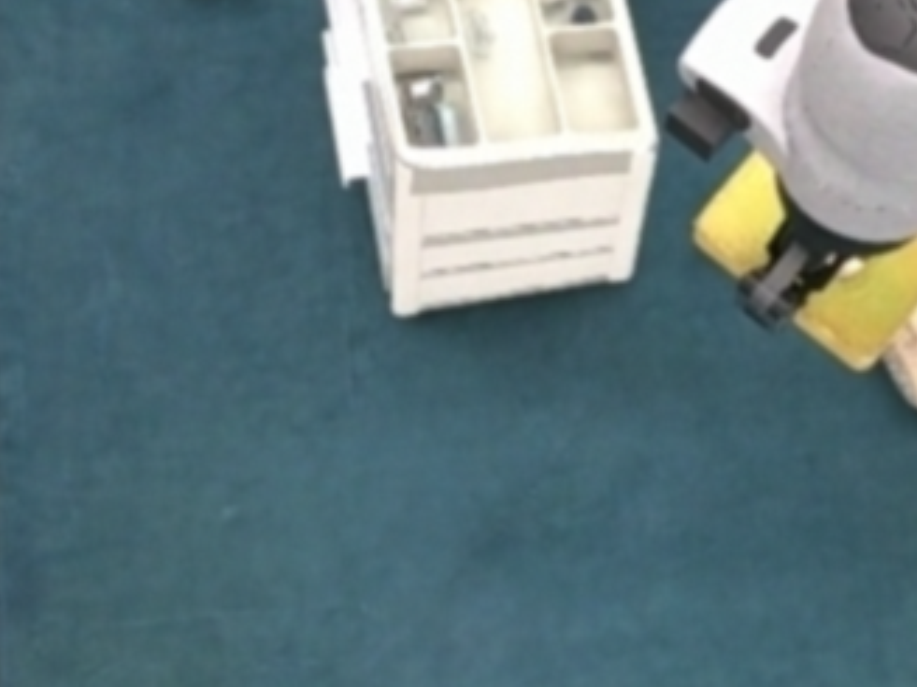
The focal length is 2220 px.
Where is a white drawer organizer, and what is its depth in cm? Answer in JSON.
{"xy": [584, 113], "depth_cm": 111.5}
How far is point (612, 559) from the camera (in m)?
1.25
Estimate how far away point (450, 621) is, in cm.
123.8
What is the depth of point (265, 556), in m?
1.25
